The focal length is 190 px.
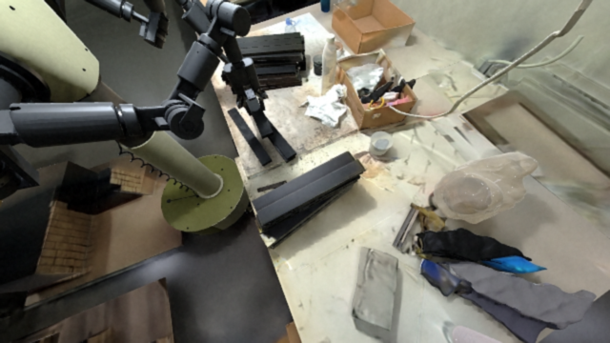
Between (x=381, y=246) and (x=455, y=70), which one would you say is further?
(x=455, y=70)

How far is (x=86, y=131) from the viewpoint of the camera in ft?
1.11

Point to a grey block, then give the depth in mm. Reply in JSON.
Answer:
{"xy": [378, 273], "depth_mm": 580}

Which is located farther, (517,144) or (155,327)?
(155,327)

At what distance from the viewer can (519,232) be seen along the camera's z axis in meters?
0.66

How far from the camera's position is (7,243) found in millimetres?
1255

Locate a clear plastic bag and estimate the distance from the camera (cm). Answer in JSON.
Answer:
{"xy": [466, 200], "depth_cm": 56.7}

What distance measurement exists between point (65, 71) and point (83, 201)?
1718 millimetres

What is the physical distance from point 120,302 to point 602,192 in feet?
8.33

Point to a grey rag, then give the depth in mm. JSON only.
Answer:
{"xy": [510, 292], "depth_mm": 543}

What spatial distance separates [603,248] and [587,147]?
0.39 m

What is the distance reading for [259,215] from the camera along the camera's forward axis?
0.59 m

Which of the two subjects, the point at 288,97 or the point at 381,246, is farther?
the point at 288,97

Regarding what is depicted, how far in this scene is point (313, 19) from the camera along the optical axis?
1.33m

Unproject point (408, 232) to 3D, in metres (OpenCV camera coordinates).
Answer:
(0.367, 0.218, 0.663)

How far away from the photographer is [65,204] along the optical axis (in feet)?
4.68

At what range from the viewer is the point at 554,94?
81.1cm

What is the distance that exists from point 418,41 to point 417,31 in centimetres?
10.4

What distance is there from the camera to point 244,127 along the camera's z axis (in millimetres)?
916

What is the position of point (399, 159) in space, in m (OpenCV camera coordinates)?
(0.415, -0.052, 0.816)
